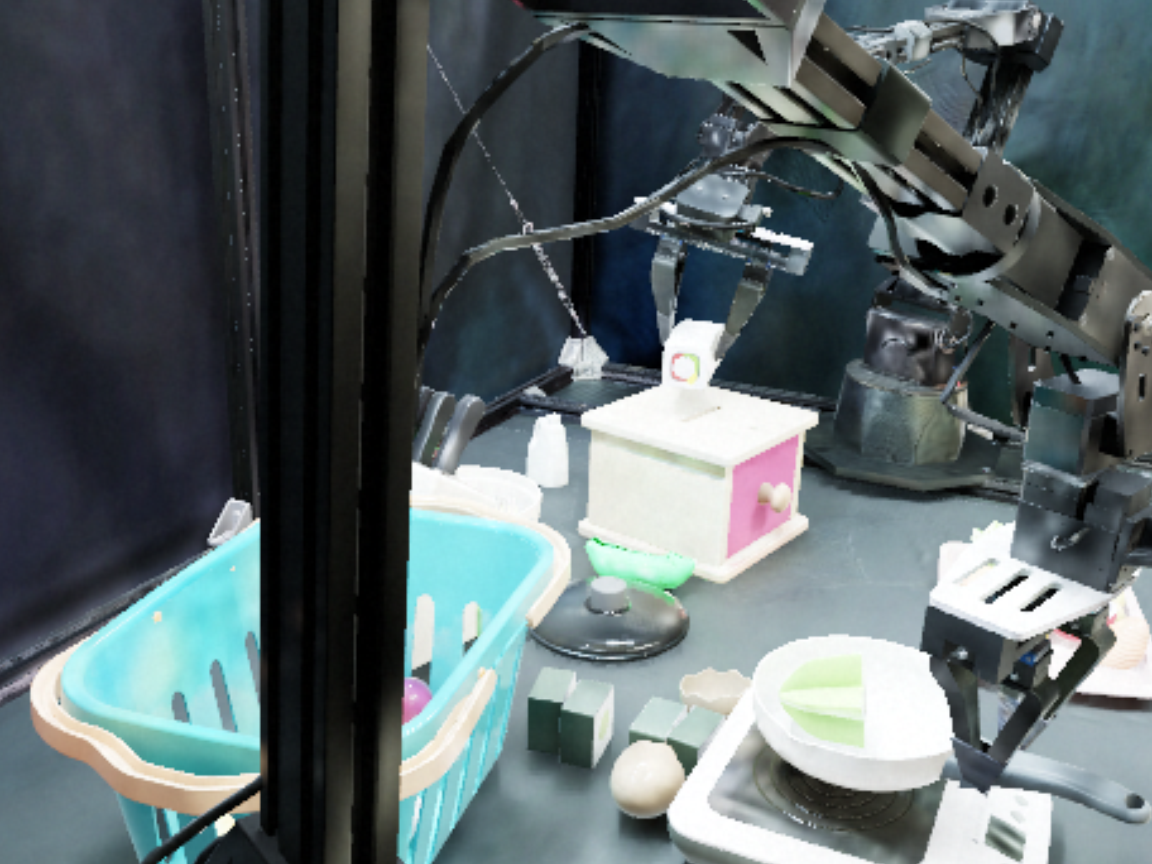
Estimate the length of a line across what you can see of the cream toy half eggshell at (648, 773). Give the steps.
Physical size ≈ 4.1 cm
Endpoints: (648, 740), (648, 818)
Size in the image = 818 - 740 = 78 px
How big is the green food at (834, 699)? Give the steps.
Physical size ≈ 4.7 cm
Endpoints: (781, 699), (866, 699)
Size in the image = 866 - 781 = 85 px
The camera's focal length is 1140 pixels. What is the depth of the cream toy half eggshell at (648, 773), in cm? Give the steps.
Distance = focal length * physical size / size in the image = 1140 * 4.1 / 78 = 59.9 cm
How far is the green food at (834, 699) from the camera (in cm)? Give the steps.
Distance = focal length * physical size / size in the image = 1140 * 4.7 / 85 = 63.0 cm
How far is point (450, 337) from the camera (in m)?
1.17
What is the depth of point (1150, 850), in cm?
62.3
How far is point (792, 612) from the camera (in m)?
0.86
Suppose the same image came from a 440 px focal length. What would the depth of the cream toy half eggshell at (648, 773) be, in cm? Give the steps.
Distance = focal length * physical size / size in the image = 440 * 4.1 / 78 = 23.1 cm
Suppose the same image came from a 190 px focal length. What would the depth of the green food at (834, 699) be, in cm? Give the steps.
Distance = focal length * physical size / size in the image = 190 * 4.7 / 85 = 10.5 cm
